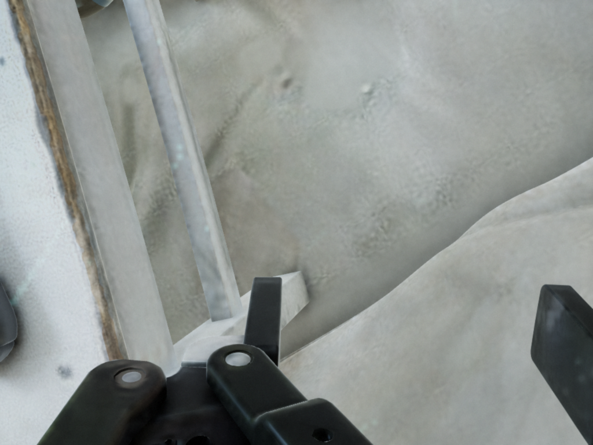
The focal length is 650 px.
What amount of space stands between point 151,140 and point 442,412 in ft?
1.07

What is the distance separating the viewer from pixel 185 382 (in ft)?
0.39

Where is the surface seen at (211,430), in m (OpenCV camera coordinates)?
(-0.015, 0.037, 0.114)

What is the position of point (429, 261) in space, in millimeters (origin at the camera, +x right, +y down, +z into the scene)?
(88, 25, 427)

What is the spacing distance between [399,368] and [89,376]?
286 mm

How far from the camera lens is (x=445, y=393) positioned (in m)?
0.34

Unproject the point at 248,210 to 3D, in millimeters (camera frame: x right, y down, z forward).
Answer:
(-39, -10, 519)

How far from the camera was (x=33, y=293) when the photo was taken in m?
0.24

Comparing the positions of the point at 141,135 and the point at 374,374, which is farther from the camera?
the point at 141,135

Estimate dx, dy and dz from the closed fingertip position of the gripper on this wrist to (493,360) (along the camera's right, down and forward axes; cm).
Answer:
(7.3, 4.9, 16.2)

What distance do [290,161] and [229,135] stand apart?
0.05 meters

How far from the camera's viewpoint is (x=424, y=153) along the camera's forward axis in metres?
0.48

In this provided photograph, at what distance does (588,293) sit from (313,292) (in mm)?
239

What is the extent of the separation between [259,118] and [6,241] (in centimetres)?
29.1

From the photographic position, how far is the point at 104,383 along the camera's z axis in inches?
4.31

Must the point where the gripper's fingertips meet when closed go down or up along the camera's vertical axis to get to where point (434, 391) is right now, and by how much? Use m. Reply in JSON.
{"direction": "down", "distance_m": 0.070}

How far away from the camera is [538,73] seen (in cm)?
41.9

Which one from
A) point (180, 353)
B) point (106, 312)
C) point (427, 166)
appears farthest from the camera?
point (427, 166)

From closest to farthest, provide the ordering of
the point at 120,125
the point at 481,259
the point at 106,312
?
1. the point at 106,312
2. the point at 481,259
3. the point at 120,125

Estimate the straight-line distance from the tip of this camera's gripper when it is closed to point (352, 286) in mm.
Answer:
339

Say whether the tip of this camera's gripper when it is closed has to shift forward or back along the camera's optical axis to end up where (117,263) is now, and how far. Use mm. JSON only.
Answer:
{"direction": "forward", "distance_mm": 100}

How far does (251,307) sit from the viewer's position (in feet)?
0.47

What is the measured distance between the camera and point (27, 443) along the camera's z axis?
0.25m

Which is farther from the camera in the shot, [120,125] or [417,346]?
[120,125]

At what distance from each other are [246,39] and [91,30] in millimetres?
139

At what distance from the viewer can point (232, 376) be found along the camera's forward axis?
0.11m

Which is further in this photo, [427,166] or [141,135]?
[141,135]
